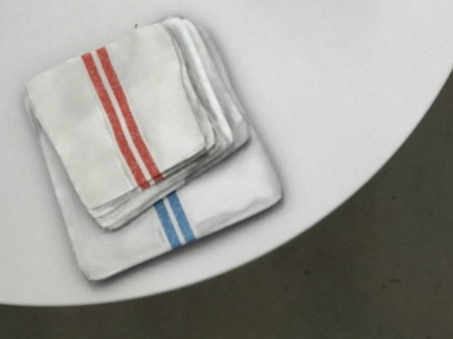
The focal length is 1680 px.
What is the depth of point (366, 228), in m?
2.398
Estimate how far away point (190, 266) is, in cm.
165.3
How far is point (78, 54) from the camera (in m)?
1.676
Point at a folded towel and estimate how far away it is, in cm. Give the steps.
Pixel: (99, 117)
Edges: (61, 159), (218, 75)
Size in the image = √((218 − 61)² + (159 − 75)²) = 178 px
Actual size ≈ 17.4 cm
Depth = focal length × actual size / size in the image = 1680 × 17.4 / 178 = 164.2 cm
